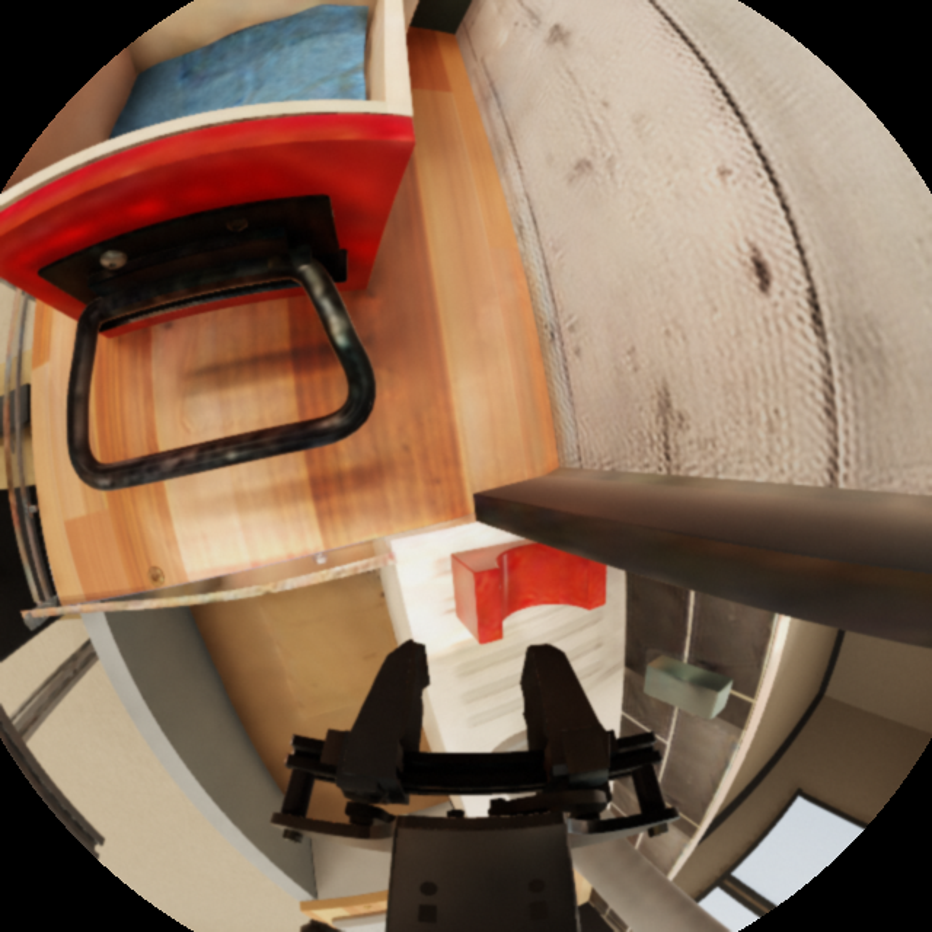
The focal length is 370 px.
Of the spot at pixel (x=257, y=332) and the red arch shaped block, which do my fingertips lie closer to? Tell me briefly.
It's the red arch shaped block that's closer.
teleop check: sideways distance from claw to the spot at pixel (x=236, y=309)? (in cm) Roughly is fine. Tell me briefly.
About 9 centimetres left.
Compute the distance between the fingertips and the spot at pixel (x=283, y=779). (in cm) Roughly is fine. Tell me briefly.
The gap is 29 centimetres.
From the fingertips, how far forward (along the gripper axis) is the spot at pixel (x=236, y=309)? (in cm) Roughly is fine. Tell me briefly.
Approx. 6 centimetres.
